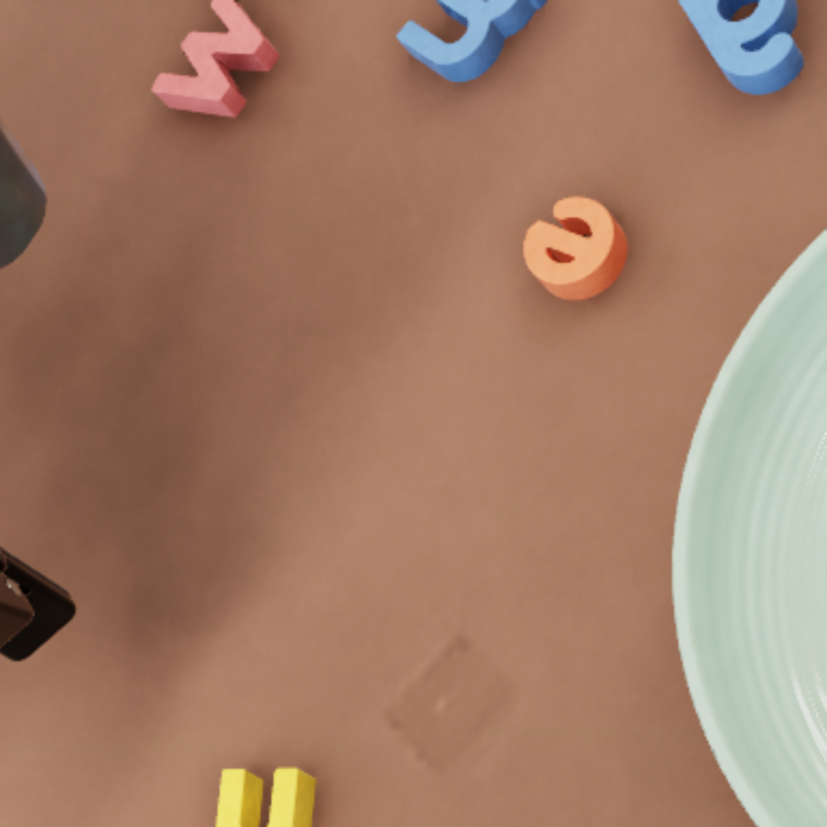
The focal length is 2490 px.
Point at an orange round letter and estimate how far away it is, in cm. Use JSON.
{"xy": [561, 255], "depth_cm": 64.6}
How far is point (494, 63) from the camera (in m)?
0.688
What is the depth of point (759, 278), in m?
0.624
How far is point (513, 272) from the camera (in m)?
0.662
